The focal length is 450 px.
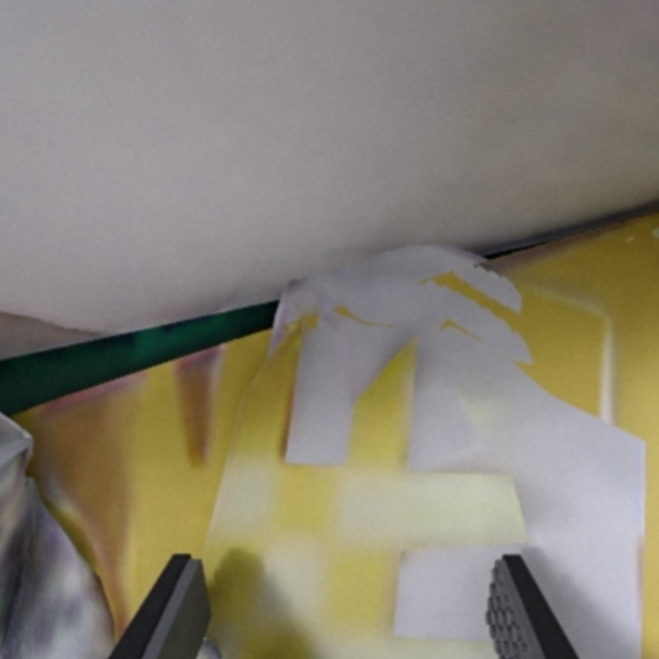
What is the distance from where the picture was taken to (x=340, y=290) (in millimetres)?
151

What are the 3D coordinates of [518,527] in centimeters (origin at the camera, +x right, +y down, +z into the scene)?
(5.6, 5.8, 12.0)

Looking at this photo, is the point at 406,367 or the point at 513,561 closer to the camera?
the point at 513,561

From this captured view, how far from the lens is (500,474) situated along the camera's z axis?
128 millimetres

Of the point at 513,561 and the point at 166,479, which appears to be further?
the point at 166,479

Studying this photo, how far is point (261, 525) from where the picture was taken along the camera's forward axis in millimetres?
123

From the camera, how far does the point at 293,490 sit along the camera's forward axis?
127 mm

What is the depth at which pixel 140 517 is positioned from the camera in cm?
12.7

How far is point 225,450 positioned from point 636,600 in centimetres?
12.7

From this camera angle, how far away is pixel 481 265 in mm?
156

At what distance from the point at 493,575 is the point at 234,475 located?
0.250 feet

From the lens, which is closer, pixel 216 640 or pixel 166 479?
pixel 216 640

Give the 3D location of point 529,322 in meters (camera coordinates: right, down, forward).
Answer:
(0.069, -0.001, 0.151)

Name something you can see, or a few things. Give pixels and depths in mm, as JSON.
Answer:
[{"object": "white paper", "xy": [452, 399], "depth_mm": 140}]

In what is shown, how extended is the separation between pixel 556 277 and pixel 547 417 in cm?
5.1

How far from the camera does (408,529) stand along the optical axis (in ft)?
0.398

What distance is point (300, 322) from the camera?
14.5 centimetres

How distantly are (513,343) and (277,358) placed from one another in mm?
78
